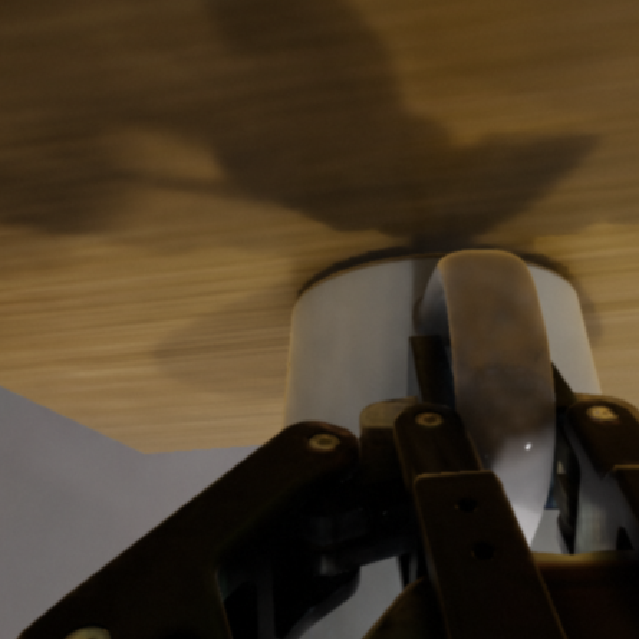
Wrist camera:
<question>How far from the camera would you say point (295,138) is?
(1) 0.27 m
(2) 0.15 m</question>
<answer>2</answer>
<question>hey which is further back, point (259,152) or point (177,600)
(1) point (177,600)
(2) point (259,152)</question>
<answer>2</answer>
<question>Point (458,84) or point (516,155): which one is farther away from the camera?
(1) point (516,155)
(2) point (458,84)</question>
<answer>1</answer>
